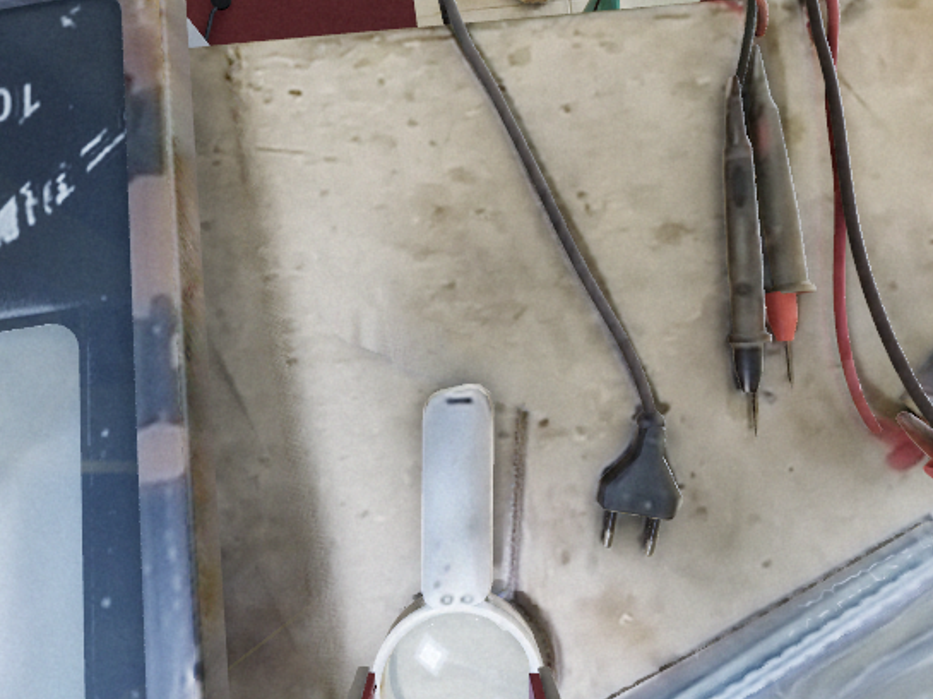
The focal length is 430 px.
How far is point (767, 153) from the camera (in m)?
0.187
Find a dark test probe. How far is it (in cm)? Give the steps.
Position in the image: (750, 321)
Opposite edges: (740, 89), (754, 421)
Size in the image = √((754 − 740)² + (421 − 89)²) = 332 px
Real size ≈ 14.7 cm
Depth = focal length × real size / size in the image = 430 × 14.7 / 332 = 19.0 cm
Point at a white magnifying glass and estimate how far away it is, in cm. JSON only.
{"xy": [452, 660], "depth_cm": 17.9}
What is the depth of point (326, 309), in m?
0.197
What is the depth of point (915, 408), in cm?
19.1
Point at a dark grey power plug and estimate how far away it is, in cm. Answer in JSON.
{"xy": [639, 478], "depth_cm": 18.2}
